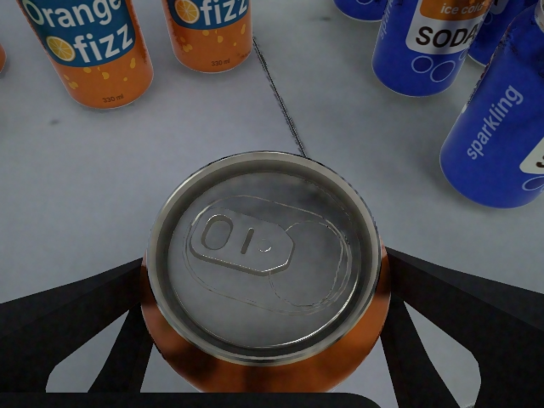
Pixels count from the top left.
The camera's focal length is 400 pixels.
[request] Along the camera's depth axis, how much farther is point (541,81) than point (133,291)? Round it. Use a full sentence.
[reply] The depth of point (541,81) minus the depth of point (133,291) comes out to 3 in.
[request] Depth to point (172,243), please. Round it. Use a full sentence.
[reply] In camera coordinates, point (172,243) has a depth of 4 in.
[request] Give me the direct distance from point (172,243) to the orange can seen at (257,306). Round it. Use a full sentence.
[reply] A string stretched from point (172,243) to the orange can seen at (257,306) would measure 1 in.
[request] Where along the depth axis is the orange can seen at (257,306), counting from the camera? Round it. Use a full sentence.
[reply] The orange can seen at (257,306) sits 3 in from the camera.
